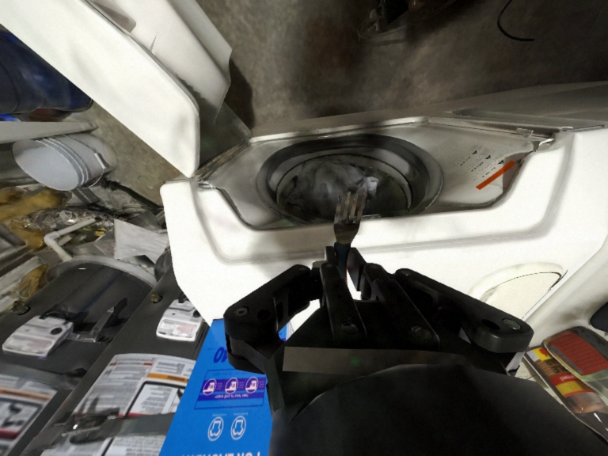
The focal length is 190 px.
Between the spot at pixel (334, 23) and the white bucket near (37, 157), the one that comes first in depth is the spot at pixel (334, 23).
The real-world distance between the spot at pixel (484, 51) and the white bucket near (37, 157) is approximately 214.2 centimetres.
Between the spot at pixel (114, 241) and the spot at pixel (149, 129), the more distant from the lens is the spot at pixel (114, 241).
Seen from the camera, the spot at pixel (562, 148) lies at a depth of 27.1 centimetres.
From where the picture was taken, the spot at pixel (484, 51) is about 82.4 centimetres away.
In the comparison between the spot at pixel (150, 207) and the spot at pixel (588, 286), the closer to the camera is the spot at pixel (588, 286).
